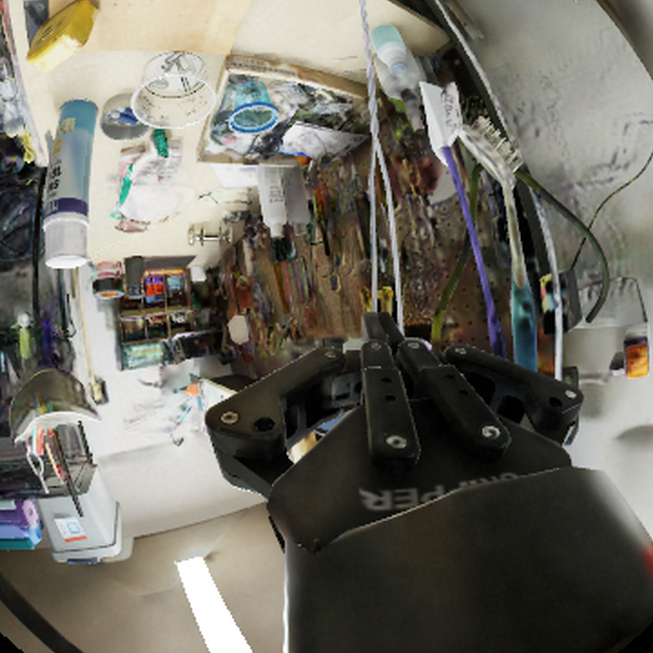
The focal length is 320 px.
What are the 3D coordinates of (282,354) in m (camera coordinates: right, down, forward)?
(-0.145, 0.093, 1.053)

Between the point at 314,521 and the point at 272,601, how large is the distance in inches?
50.93

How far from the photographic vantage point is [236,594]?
3.037 ft

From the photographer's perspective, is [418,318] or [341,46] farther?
[418,318]

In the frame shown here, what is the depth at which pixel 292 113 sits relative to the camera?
0.477m

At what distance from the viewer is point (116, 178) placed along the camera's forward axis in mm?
530

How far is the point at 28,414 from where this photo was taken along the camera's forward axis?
705 mm

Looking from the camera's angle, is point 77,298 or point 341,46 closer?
point 341,46

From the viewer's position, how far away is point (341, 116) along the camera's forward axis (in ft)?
1.618

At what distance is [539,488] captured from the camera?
3.6cm

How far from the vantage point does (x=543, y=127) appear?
312 mm

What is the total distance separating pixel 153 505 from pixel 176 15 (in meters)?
1.886

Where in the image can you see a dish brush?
(490,149)

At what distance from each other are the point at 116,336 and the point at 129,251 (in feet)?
1.862

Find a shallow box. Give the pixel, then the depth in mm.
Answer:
(291, 144), 517 mm

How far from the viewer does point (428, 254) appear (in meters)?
0.495

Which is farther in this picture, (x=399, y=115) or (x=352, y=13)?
(x=399, y=115)

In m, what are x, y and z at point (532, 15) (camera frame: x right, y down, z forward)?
(0.311, -0.438, 0.241)

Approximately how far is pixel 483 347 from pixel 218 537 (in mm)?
1560
